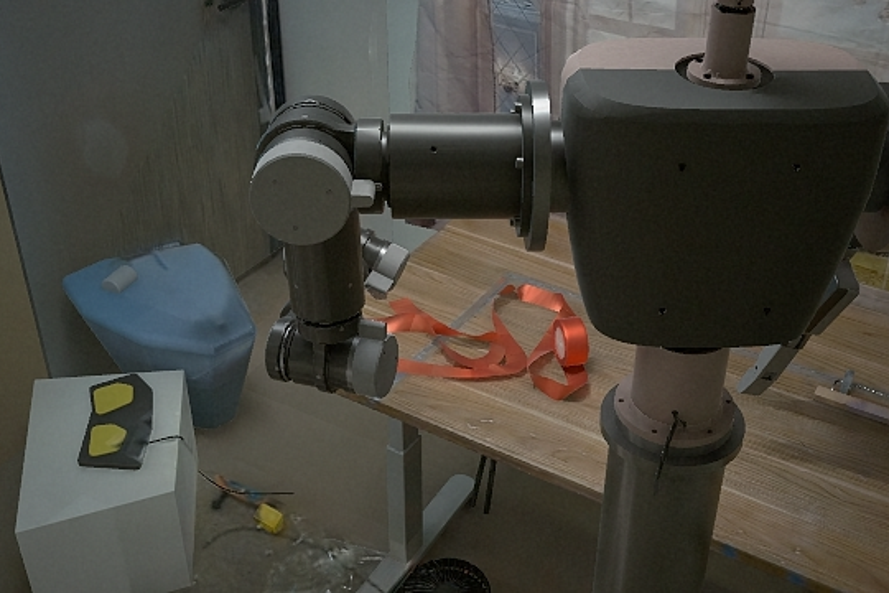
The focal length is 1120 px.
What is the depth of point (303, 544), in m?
2.784
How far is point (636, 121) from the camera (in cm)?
97.9
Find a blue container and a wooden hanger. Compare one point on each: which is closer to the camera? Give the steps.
Blue container: at (137, 325), depth ≈ 284.5 cm
Wooden hanger: at (878, 412), depth ≈ 188.6 cm
Depths: 188.6 < 284.5
Closer: wooden hanger
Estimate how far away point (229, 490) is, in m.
2.954
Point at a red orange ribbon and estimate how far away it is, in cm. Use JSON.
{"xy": [575, 345], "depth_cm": 194.2}
